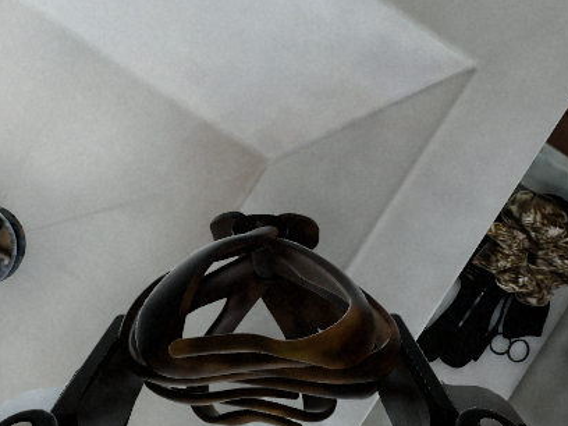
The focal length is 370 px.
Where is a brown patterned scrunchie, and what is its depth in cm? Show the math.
Pixel: (519, 255)
Endpoints: (501, 288), (565, 214)
Size in the image = √((565 − 501)² + (288 − 214)²) = 98 px
Real size ≈ 10.2 cm
Depth = focal length × real size ÷ size in the image = 370 × 10.2 ÷ 98 = 38.5 cm
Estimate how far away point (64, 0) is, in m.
0.281
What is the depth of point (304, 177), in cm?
25.6
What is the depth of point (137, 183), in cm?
30.8
